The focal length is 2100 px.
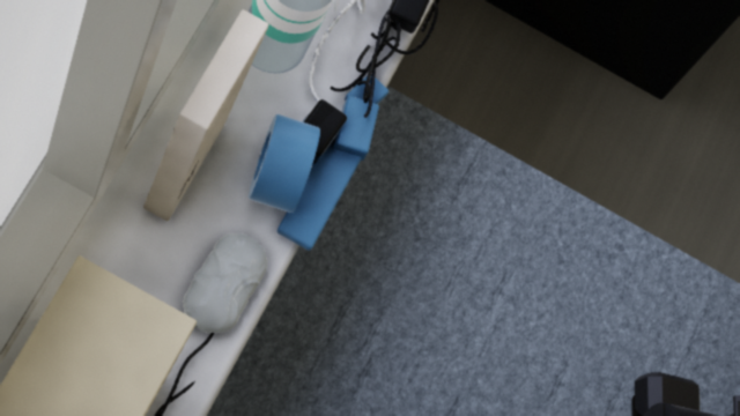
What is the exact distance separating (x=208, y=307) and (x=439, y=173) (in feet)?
1.578

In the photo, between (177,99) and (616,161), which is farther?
(616,161)

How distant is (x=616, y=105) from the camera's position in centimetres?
314.1

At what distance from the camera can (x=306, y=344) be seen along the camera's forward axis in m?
2.091

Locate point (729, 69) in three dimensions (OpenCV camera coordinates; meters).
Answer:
(0.548, -0.211, 3.210)

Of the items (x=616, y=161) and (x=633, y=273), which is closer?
(x=633, y=273)

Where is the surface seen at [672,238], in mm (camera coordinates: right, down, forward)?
(443, 45, 3084)

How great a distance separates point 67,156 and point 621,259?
72.0cm

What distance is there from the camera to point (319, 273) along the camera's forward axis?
6.959 ft

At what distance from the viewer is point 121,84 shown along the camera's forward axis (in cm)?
154.9

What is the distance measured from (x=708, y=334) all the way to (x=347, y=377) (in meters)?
0.394

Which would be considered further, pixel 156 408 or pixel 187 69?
pixel 187 69

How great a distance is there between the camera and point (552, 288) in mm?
2177

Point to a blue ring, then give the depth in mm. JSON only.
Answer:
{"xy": [280, 156], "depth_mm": 1779}

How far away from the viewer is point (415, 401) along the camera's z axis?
2097mm

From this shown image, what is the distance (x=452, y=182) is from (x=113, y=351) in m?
0.671

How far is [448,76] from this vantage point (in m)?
3.090

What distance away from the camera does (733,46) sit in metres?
3.226
